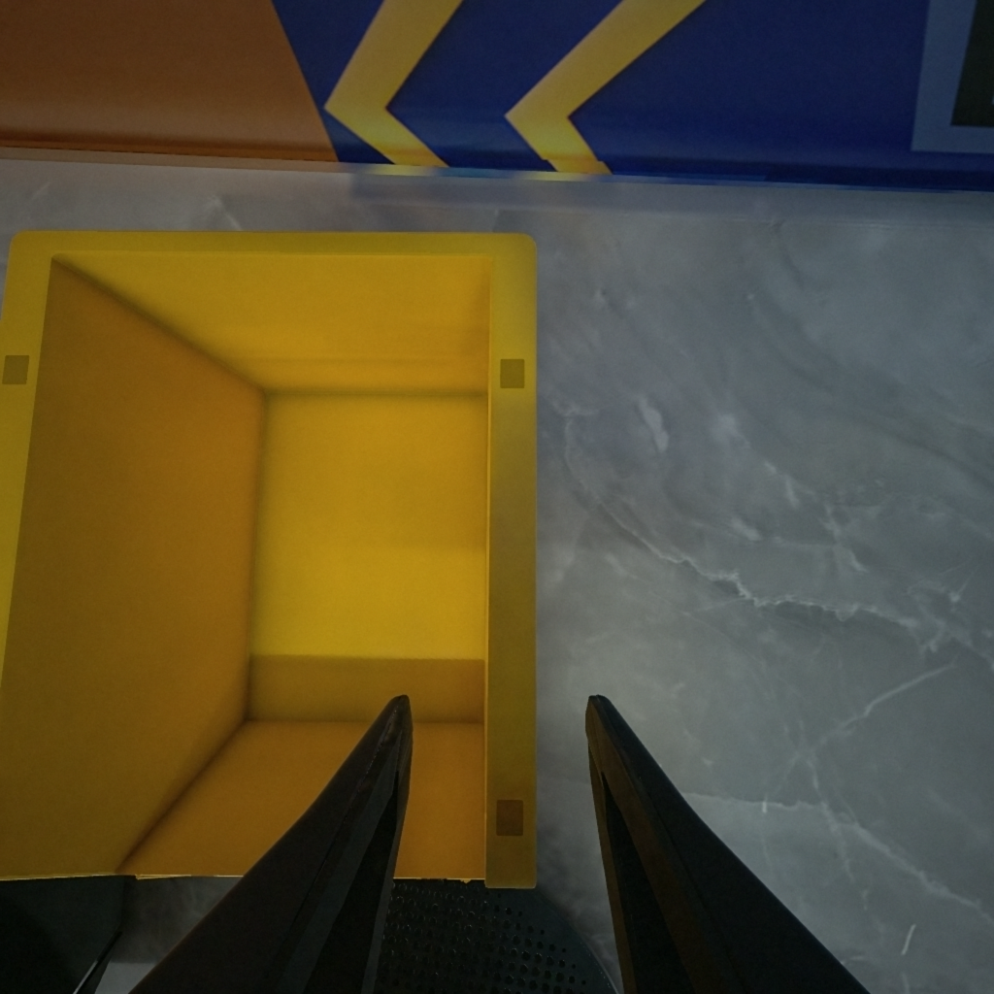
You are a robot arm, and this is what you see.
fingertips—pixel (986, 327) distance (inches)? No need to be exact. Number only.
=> 11
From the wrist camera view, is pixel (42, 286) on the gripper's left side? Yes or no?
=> Yes
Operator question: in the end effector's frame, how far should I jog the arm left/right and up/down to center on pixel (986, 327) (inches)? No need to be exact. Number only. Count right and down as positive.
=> (9, -4)
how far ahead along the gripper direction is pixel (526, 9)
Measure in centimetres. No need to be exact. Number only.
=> 13
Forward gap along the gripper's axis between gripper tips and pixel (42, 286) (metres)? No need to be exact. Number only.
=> 0.03
